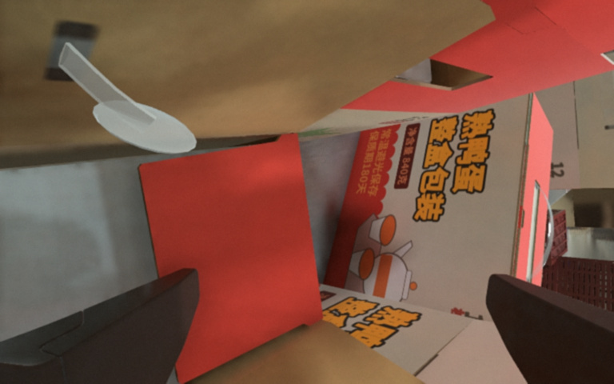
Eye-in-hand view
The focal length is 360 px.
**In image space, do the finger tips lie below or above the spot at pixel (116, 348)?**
above

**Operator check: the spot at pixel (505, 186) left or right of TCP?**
right

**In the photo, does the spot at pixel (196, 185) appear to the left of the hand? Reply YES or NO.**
YES

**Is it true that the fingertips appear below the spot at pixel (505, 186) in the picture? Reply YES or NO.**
YES

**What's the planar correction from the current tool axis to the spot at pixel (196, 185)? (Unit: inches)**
left: 2 inches and up: 1 inch

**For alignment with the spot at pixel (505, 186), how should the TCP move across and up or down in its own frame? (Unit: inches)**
right: 7 inches and down: 1 inch

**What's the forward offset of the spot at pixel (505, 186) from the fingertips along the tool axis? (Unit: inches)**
10 inches

